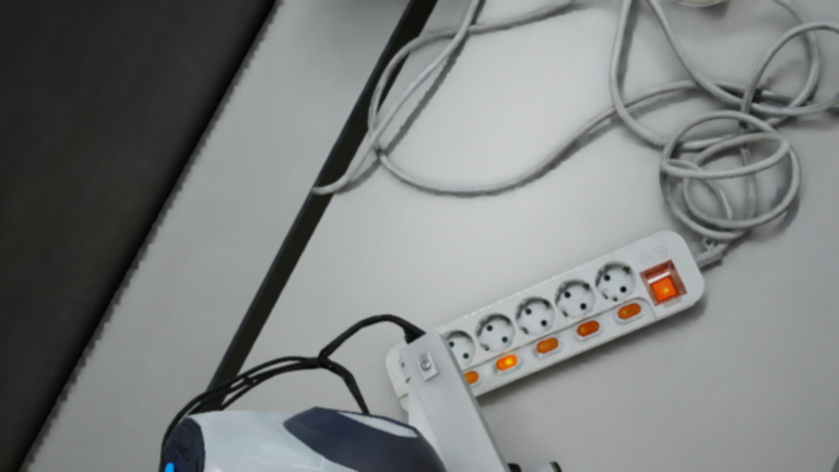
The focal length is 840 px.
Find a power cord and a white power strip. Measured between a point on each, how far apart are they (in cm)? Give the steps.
Power cord: pixel (747, 133), depth ~ 82.5 cm
White power strip: pixel (504, 347), depth ~ 83.0 cm
Difference in the image plane ~ 32.0 cm
Depth difference = 83.0 - 82.5 = 0.5 cm
Straight-line distance = sqrt(difference in the image plane**2 + depth difference**2) = sqrt(32.0**2 + 0.5**2) = 32.0 cm
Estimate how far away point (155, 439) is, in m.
0.908
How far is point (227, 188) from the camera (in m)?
0.940
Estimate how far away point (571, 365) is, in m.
0.836
